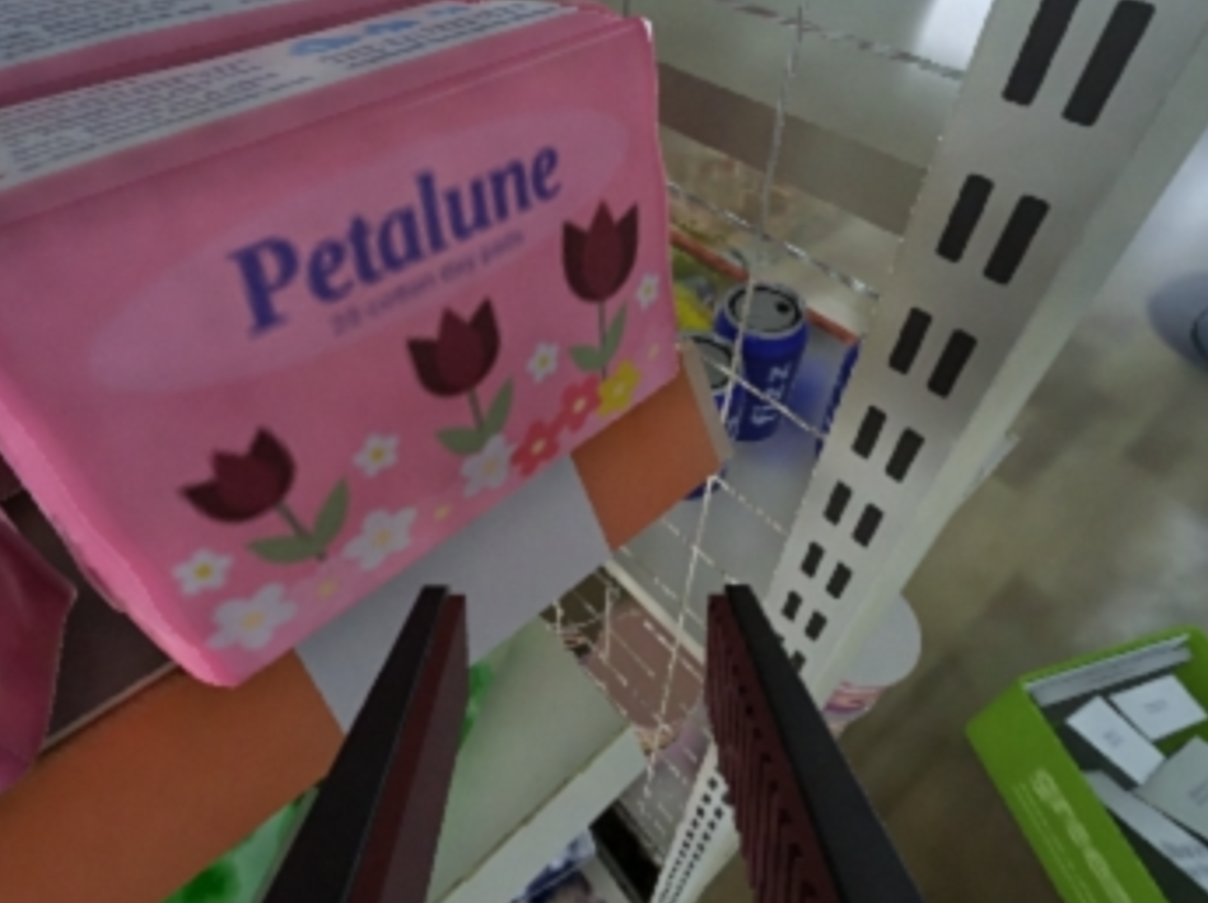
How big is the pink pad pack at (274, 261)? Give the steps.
Real size ≈ 12.4 cm
Endpoints: (1, 454), (622, 17)
Size in the image = √((622 − 1)² + (454 − 17)²) = 759 px
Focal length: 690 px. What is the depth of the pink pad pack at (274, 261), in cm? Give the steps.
Depth = focal length × real size ÷ size in the image = 690 × 12.4 ÷ 759 = 11.3 cm
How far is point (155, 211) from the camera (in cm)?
9.3
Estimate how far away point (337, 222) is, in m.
0.109
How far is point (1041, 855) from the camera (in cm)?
89.6
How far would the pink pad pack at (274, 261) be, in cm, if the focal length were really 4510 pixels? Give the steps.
Depth = focal length × real size ÷ size in the image = 4510 × 12.4 ÷ 759 = 73.7 cm
